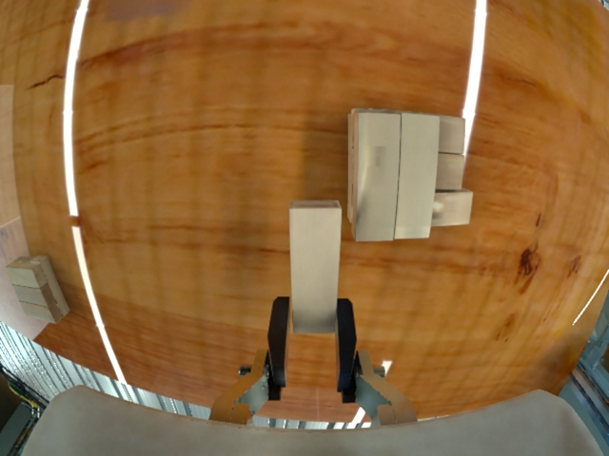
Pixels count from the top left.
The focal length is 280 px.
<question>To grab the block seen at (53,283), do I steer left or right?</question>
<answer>left</answer>
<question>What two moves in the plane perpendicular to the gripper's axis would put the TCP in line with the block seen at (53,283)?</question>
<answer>0.295m left / 0.040m down</answer>
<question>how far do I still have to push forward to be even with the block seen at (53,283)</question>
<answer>0.058m</answer>
